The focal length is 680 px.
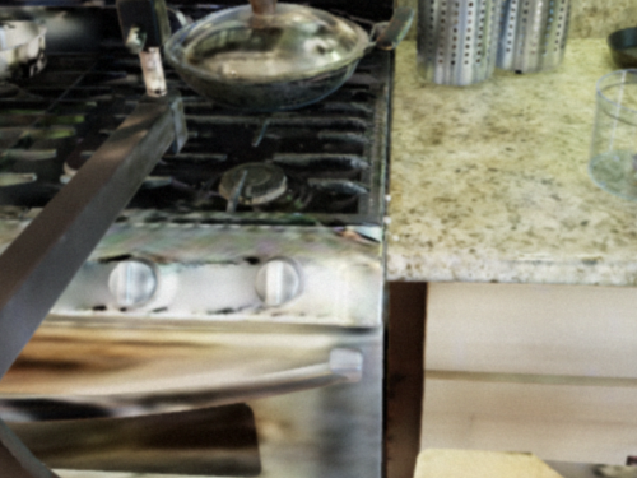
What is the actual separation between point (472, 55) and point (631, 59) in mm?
238

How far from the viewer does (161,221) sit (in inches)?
27.95

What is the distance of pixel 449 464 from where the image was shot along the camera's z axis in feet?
1.75

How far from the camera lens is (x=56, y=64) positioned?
3.736ft

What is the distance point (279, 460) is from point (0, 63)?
67.2 centimetres

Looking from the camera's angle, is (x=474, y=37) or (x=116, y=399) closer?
(x=116, y=399)

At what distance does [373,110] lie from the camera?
0.90 meters

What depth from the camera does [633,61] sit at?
0.98 metres

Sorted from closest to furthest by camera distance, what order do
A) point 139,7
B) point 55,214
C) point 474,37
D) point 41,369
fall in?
point 55,214 < point 139,7 < point 41,369 < point 474,37

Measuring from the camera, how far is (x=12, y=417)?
0.64 meters

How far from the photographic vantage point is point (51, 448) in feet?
2.63

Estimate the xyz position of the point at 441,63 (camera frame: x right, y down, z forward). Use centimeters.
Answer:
(18.6, -26.5, 102.0)

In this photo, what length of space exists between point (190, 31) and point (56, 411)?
510 mm

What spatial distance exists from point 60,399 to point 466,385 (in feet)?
1.42

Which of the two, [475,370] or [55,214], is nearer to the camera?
[55,214]

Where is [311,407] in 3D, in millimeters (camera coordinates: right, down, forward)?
(-7, 179, 718)

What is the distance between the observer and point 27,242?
0.28 meters
